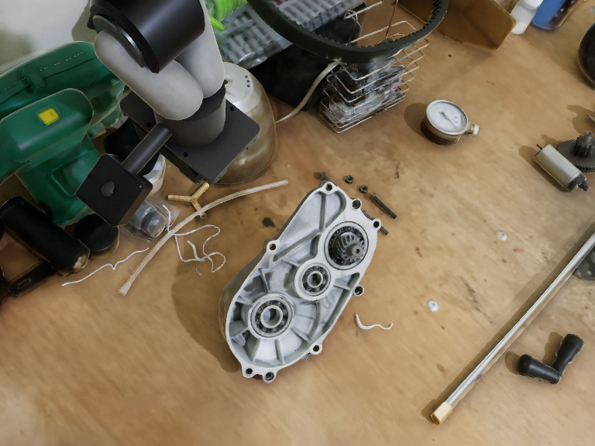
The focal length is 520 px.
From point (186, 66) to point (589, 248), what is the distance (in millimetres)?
534

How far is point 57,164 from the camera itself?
0.48 meters

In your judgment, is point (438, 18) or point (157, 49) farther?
point (438, 18)

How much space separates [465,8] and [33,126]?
638 mm

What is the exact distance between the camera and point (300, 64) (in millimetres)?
678

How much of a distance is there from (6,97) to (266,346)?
32.5cm

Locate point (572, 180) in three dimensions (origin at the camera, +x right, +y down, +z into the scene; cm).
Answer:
(35.9, -5.6, 67.5)

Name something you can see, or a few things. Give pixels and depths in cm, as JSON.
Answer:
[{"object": "black spark plug cap", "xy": [559, 365], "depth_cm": 54.6}, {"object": "long metal rod", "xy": [481, 369], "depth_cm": 53.2}, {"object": "black drive belt", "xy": [356, 54], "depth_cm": 58.7}, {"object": "metal casting", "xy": [312, 246], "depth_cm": 49.7}, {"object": "round pressure gauge", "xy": [442, 129], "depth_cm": 67.8}, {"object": "black cylinder", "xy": [63, 259], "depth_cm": 49.5}]

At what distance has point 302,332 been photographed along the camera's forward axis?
0.51 meters

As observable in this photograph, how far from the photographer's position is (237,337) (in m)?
0.50

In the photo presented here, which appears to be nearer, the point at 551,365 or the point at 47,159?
the point at 47,159

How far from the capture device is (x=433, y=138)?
0.70 metres

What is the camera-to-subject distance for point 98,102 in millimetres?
557

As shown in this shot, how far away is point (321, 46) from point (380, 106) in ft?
0.54

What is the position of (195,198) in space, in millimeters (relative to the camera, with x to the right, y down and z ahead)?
(-117, -28, 592)

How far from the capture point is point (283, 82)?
68.9 cm

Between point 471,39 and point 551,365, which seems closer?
point 551,365

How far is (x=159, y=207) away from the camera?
58.5cm
